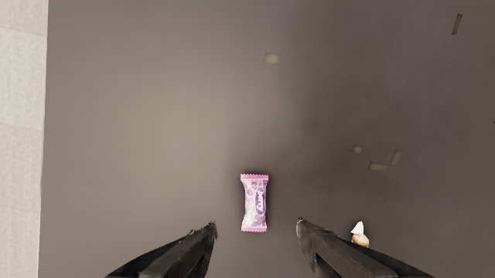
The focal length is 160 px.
**Camera view: the spot at pixel column 465, row 228 left or right of the gripper?**
Right.

**Right or left: which way to slide the gripper toward the spot at pixel column 80, row 77?**
Left.

**Which way in the onboard image, up or down, gets the tool pointing at the spot at pixel column 465, row 228?**
Down.

**Along the approach direction, how far must the gripper still advance to reach the spot at pixel column 199, row 208?**
46 mm.

**How far to the left or right of where the gripper is pointing is the spot at pixel column 199, row 208?**
Left: 59 mm.

**How deep is the spot at pixel column 80, row 77 relative to the fingertips, in the gripper's pointing direction?**
50 mm.

**How far to go forward till I'm level with the spot at pixel column 465, row 228?**
43 mm.

